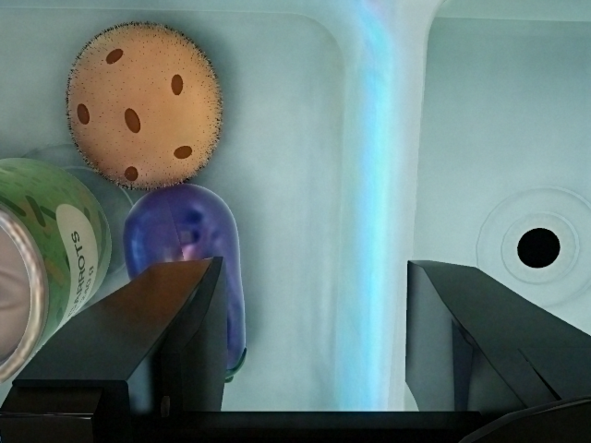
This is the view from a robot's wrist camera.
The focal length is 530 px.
Lateral offset direction of the brown spotted toy at (167, 108) relative to the TCP: left or right? Answer in a sentence.
To line up with the brown spotted toy at (167, 108), the gripper must shift left.
Check whether pixel (283, 293) sits less than 210 mm away from the jaw tips.
Yes.
What is the depth value of the brown spotted toy at (167, 108)? Answer in a sentence.
Relative to the camera, the brown spotted toy at (167, 108) sits at a depth of 164 mm.
How far must the end effector move forward until its tips are level with pixel (574, 216)? Answer in a sentence.
Depth-wise, along the approach, pixel (574, 216) lies in front of the fingers by 98 mm.
Approach-axis distance from fingertips to pixel (23, 288), please. Answer in a sentence.
Pixel (23, 288) lies ahead of the gripper tips, along the gripper axis, by 44 mm.
Check: pixel (23, 288) lies to the left of the end effector?
Yes.
what sideways move puts the gripper in line with pixel (574, 216)? Answer in a sentence.
The left/right displacement of pixel (574, 216) relative to the tool tip is 101 mm right.
